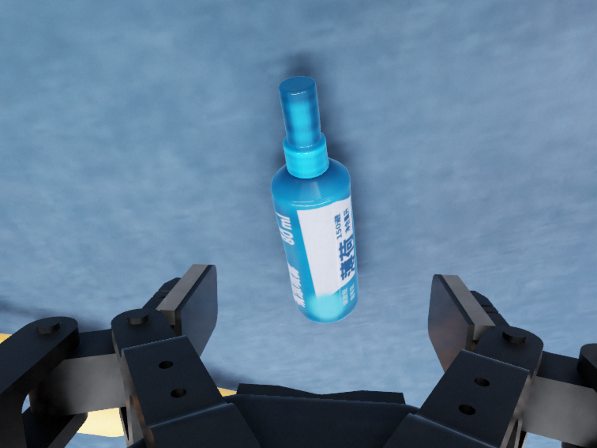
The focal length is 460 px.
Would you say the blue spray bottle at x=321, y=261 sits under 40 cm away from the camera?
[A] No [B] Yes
B
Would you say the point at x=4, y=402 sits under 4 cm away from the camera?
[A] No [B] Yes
A
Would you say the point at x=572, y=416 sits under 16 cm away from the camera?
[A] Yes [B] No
A
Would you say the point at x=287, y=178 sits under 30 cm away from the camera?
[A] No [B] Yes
B
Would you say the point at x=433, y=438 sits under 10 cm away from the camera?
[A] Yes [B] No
A
